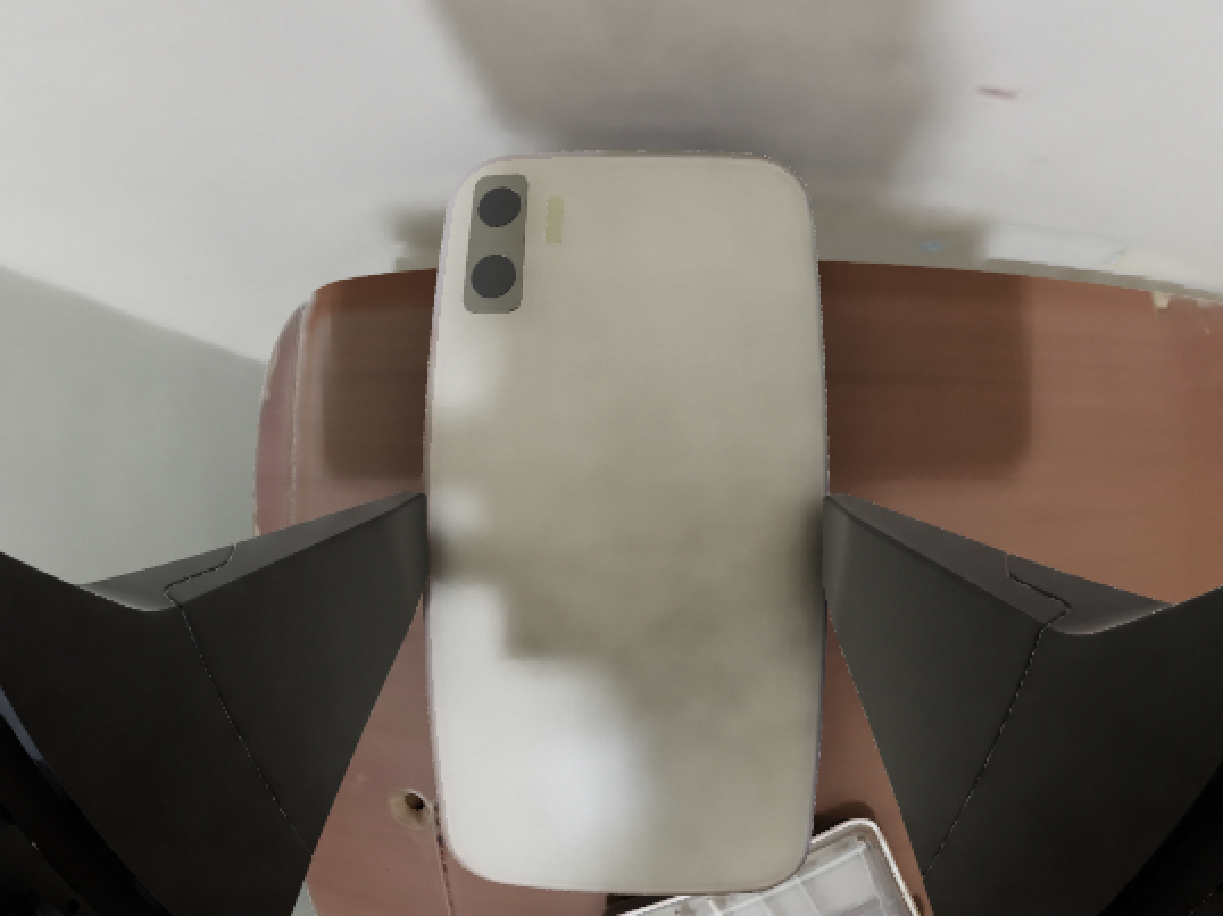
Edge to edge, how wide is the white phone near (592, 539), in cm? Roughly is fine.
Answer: 6 centimetres
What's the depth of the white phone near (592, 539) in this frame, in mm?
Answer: 86 millimetres
